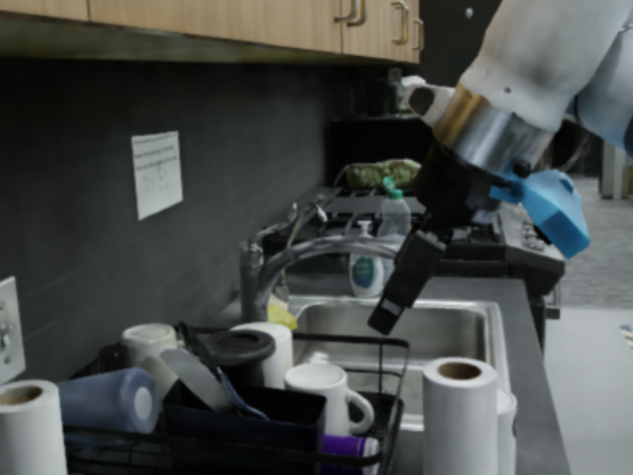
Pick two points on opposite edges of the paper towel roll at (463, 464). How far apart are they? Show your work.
Real size: about 6.5 cm
Endpoints: (424, 465), (497, 464)
Size in the image = sqrt((497 - 424)^2 + (465 - 464)^2) = 73 px
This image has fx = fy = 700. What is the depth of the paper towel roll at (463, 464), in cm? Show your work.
Distance = focal length * real size / size in the image = 700 * 6.5 / 73 = 62.3 cm
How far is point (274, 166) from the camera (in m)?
1.858
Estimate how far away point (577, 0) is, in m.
0.492
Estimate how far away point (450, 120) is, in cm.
55.7
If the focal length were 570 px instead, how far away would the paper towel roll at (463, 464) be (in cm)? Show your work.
Distance = focal length * real size / size in the image = 570 * 6.5 / 73 = 50.8 cm
